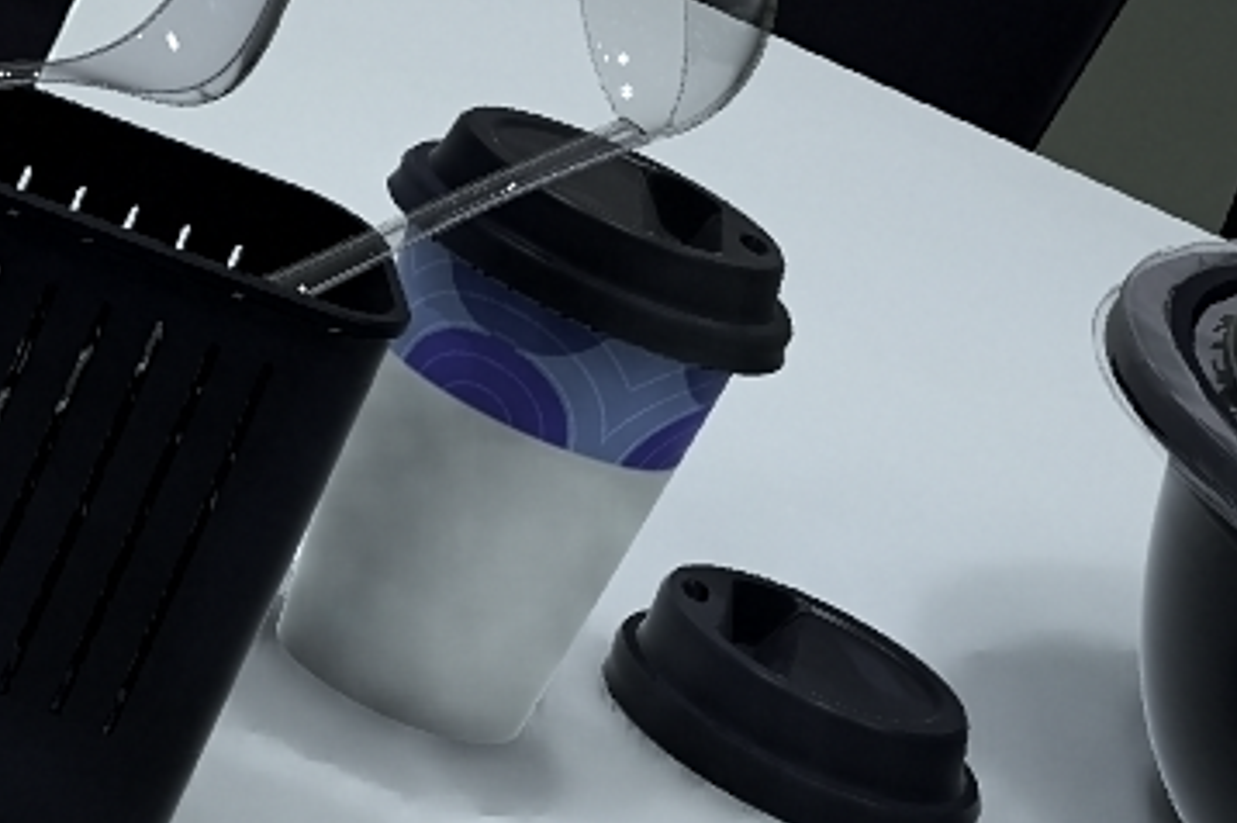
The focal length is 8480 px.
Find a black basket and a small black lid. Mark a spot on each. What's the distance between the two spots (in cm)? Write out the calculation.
Black basket: at (63, 606), depth ~ 143.5 cm
Small black lid: at (820, 731), depth ~ 164.7 cm
Offset in the image plane ~ 13.6 cm
Depth offset = 164.7 - 143.5 = 21.2 cm
Distance = sqrt(offset in the image plane**2 + depth offset**2) = sqrt(13.6**2 + 21.2**2) = 25.2 cm
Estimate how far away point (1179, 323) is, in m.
1.739
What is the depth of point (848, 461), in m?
1.892
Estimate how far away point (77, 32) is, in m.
1.942
